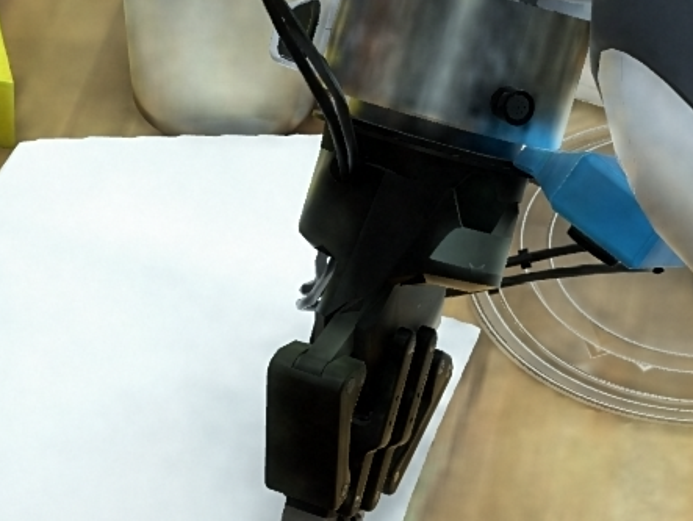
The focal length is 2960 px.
Which is nearer in depth, the surface at (396, 2) or the surface at (462, 402)? Answer in a sentence. Of the surface at (396, 2) and the surface at (462, 402), the shallower in depth is the surface at (396, 2).
How far is the surface at (448, 395) to the surface at (396, 2)? Answer in a sentence. The estimated distance from the surface at (396, 2) to the surface at (448, 395) is 0.207m.
Quick one: depth of the surface at (448, 395)? Answer in a sentence. The range from the camera to the surface at (448, 395) is 1.141m.
what is distance of the surface at (266, 246) to the camera
Answer in a sentence. The z-distance from the camera to the surface at (266, 246) is 1.197m.
I'd like the distance from the camera to the surface at (269, 157). Answer in a sentence. The surface at (269, 157) lies at roughly 1.252m from the camera.
What's the depth to the surface at (77, 452)? Answer in a sentence. The surface at (77, 452) sits 1.091m from the camera.
Let me know the depth of the surface at (7, 244). Answer in a sentence. The camera sees the surface at (7, 244) at a depth of 1.150m.
